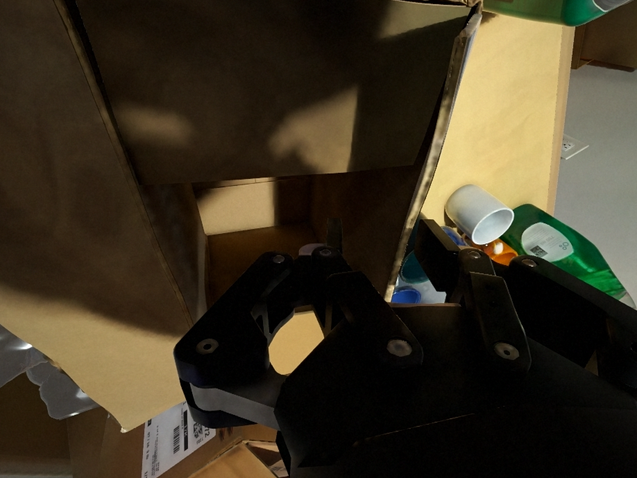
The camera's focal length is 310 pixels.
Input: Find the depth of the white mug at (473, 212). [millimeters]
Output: 526mm
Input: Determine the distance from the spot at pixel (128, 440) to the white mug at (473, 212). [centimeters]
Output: 66.2cm
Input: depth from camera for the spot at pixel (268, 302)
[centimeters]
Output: 13.1cm
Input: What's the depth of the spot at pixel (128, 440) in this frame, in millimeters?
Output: 469mm
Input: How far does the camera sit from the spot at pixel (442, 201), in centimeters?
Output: 58.0cm
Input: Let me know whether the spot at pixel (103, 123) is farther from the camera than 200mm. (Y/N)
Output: N
